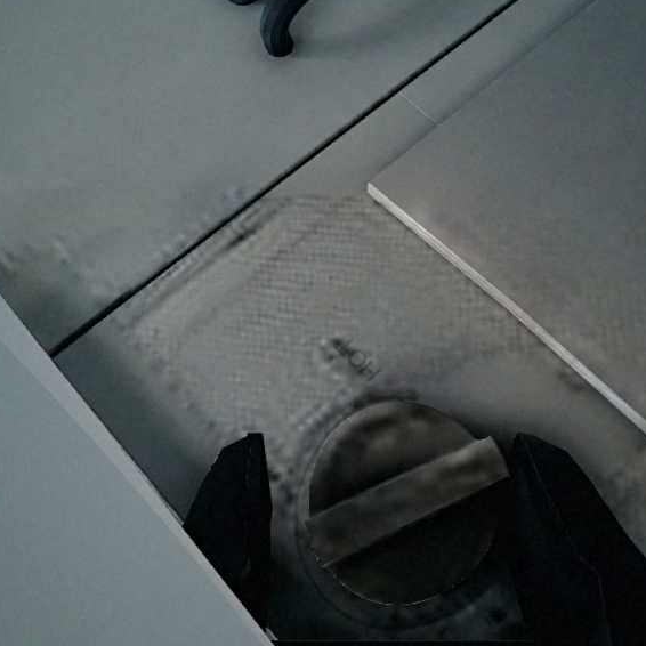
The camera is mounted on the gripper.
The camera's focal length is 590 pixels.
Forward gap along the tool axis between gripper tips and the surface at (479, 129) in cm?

8.3

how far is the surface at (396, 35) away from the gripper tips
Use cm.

13.8

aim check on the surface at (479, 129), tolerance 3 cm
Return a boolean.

False

